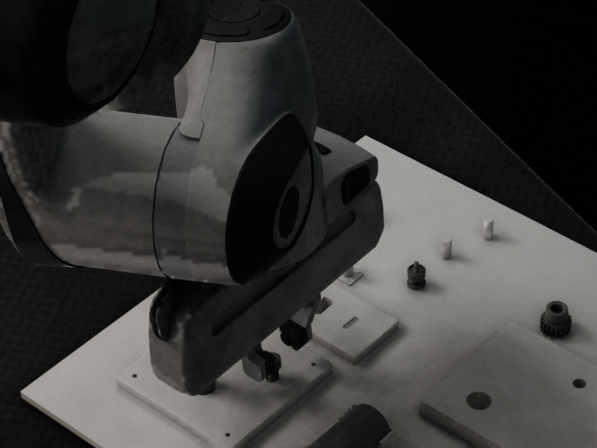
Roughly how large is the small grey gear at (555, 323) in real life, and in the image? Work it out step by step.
Physical size ≈ 2.8 cm
Edges: (554, 339), (557, 301)
Size in pixels = √((557 − 554)² + (339 − 301)²) = 38 px
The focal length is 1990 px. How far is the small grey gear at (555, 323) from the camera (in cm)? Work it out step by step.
Distance = focal length × physical size / size in pixels = 1990 × 2.8 / 38 = 146.6 cm
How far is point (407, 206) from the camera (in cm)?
156.3
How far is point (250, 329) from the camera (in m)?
1.33
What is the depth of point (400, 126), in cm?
165.1
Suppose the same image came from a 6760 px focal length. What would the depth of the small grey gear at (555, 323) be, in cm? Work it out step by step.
Distance = focal length × physical size / size in pixels = 6760 × 2.8 / 38 = 498.1 cm
